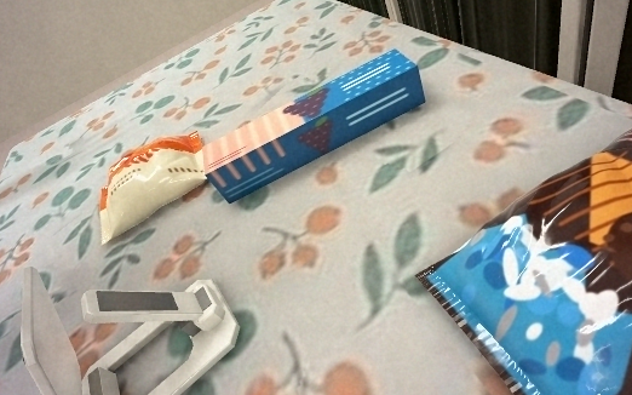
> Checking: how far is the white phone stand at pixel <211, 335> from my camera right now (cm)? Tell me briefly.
I'd say 26.0 cm.
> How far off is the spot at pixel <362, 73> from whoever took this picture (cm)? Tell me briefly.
Around 34.3 cm.
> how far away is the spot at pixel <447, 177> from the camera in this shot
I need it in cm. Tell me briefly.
I'd say 27.7 cm.
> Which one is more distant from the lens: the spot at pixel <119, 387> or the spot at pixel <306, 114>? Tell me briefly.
Farther: the spot at pixel <306, 114>
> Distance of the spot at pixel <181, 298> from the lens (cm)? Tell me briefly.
Depth: 26.0 cm.
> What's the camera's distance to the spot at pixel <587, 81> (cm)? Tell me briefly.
Approximately 31.8 cm.
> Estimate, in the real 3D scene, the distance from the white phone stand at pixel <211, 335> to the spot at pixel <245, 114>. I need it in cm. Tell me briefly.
I get 27.8 cm.
